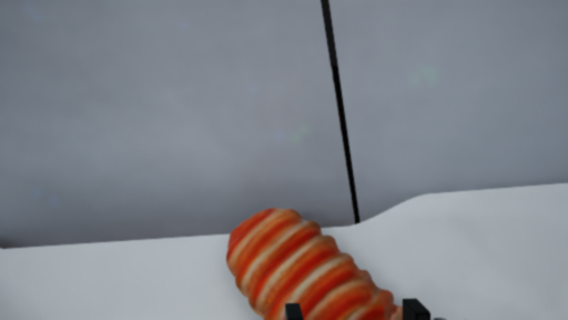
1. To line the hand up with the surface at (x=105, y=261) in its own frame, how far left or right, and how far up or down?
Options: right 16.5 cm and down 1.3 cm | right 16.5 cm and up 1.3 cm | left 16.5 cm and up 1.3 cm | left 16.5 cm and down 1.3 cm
left 16.5 cm and down 1.3 cm
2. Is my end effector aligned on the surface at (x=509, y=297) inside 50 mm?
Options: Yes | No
No
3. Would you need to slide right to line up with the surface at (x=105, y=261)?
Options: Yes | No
No
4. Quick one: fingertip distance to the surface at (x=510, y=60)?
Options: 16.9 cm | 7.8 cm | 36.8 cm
16.9 cm
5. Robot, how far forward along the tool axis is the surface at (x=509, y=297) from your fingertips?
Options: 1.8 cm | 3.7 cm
3.7 cm
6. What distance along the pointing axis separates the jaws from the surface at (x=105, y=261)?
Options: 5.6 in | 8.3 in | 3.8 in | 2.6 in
5.6 in
